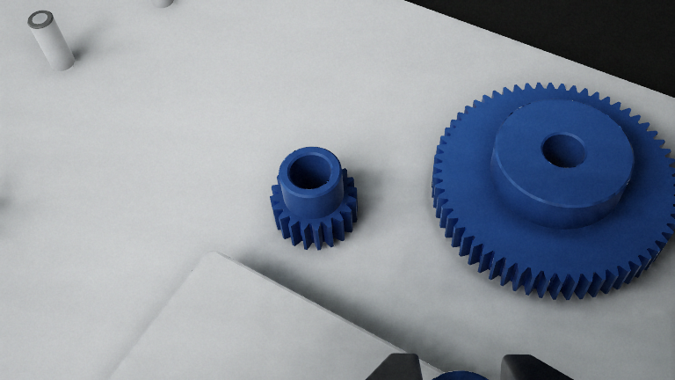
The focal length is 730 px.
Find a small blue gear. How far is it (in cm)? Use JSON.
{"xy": [304, 201], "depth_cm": 17.8}
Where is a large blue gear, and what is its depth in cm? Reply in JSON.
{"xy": [534, 200], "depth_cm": 17.4}
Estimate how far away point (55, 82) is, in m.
0.23
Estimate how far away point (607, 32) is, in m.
0.24
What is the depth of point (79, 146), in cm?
21.5
